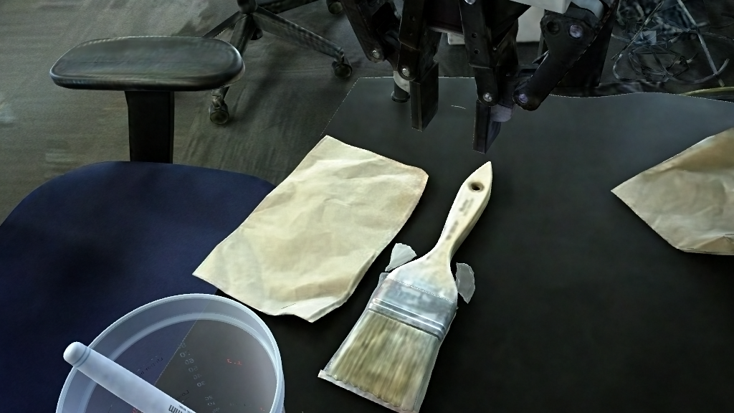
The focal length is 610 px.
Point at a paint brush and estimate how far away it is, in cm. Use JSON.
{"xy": [386, 368], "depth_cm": 35.8}
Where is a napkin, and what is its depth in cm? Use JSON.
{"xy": [310, 240], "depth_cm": 43.9}
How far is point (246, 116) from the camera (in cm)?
169.9
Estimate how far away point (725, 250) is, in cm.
38.9
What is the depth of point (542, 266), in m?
0.41
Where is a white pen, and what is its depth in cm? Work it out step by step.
Pixel: (139, 395)
Edges: (120, 397), (134, 374)
Size in pixels = √((134 - 120)² + (397 - 374)²) = 27 px
Real size ≈ 1.1 cm
Depth = focal length × real size / size in pixels = 610 × 1.1 / 27 = 24.9 cm
